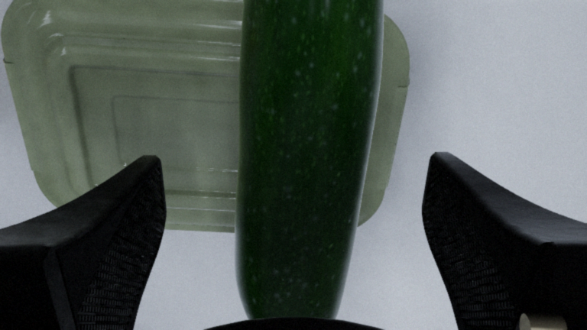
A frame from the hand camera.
I'd like the distance from the camera to the surface at <32, 80>. In mm, please.
184
Is the surface at <428, 202> at less than 100 millimetres from the camera? True or false?
false
Work out how far the surface at <513, 319> is from the camera's viewpoint. In mm, please.
94
What distance is the surface at <29, 323> from the camera at? In mm, please.
85
What depth does the camera see the surface at <276, 18> at? In mm, please.
133
